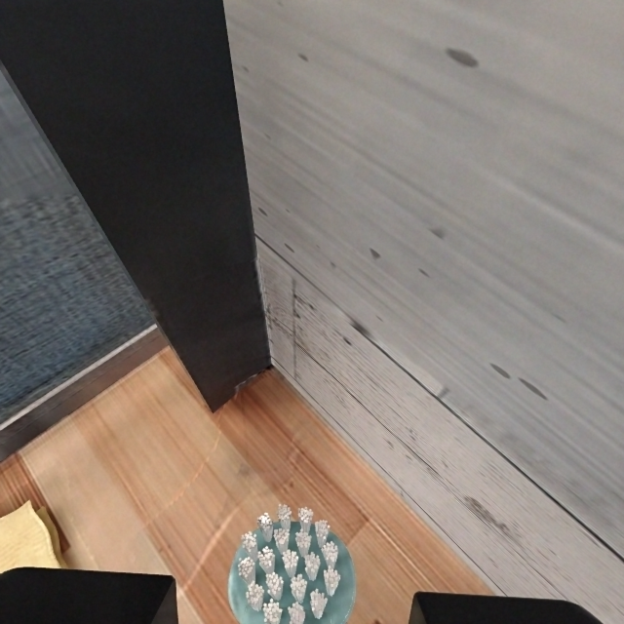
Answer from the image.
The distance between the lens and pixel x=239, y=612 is 0.121m.
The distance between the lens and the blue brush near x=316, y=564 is 0.120m.
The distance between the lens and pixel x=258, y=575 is 0.129m.
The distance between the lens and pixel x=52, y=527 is 0.199m.
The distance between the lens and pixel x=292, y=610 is 0.111m.
